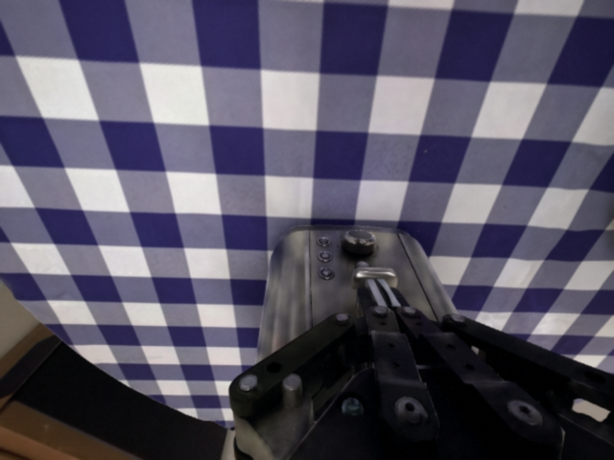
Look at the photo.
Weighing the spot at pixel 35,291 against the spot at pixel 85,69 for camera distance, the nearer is the spot at pixel 85,69.
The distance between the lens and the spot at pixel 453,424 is 0.066 meters.
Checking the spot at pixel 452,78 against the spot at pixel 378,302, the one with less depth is the spot at pixel 378,302.
